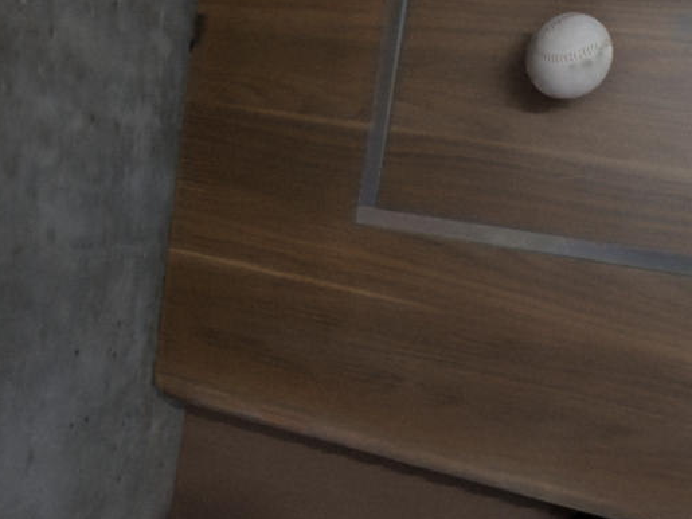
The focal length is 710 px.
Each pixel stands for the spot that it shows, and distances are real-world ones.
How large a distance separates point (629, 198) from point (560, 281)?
0.101 m

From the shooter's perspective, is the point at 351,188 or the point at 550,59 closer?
the point at 550,59

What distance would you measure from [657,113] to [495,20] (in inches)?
6.96

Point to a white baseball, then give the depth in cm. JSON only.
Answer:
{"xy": [565, 38], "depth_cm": 62.1}

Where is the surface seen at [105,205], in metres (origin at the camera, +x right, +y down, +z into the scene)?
(-0.239, -0.054, 0.703)

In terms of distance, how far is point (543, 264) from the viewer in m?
0.710

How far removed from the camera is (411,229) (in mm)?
743

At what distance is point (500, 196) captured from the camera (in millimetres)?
716

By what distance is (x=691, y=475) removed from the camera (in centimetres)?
68.6

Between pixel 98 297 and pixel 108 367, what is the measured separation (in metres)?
0.089

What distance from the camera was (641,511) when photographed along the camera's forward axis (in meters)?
0.701

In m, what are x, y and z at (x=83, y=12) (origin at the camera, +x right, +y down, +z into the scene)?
(-0.228, -0.214, 0.621)

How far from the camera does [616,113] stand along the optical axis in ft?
2.240

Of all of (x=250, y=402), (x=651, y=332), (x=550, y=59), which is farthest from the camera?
(x=250, y=402)

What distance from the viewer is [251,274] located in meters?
0.795

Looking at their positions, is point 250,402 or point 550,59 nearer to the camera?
point 550,59

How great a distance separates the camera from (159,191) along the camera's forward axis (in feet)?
2.599

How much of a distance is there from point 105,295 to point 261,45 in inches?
12.37
